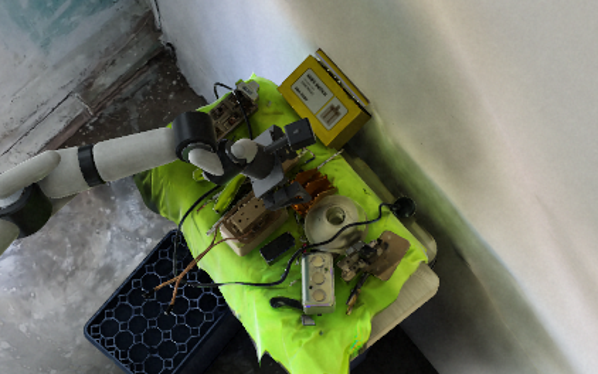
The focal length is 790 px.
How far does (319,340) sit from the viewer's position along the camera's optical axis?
1.334m

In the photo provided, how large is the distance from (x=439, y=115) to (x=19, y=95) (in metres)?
1.884

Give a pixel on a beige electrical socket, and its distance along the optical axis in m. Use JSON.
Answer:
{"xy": [240, 227], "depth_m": 1.355}

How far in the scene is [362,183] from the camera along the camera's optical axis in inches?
57.47

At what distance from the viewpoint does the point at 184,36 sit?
258.7cm

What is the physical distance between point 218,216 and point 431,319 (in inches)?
33.06

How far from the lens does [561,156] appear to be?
0.975m

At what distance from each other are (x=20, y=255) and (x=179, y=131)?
5.446 ft

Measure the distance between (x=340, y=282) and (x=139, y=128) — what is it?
1593mm

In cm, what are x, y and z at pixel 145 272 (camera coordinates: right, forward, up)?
(-45.9, 235.5, -25.6)

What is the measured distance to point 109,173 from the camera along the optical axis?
1.178 meters

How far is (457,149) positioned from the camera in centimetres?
124.3

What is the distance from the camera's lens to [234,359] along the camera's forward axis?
2432 mm

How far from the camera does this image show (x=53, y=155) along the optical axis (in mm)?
1165

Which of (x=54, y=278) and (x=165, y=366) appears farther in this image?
(x=54, y=278)

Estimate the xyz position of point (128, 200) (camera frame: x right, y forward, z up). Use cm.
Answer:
(-57.8, 267.7, -4.6)

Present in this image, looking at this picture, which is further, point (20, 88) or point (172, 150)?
point (20, 88)

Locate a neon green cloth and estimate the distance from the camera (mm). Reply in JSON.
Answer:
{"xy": [284, 344], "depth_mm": 1359}

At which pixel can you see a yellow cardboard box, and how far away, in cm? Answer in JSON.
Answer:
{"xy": [339, 111], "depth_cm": 146.8}

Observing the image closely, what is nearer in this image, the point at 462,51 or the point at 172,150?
the point at 462,51
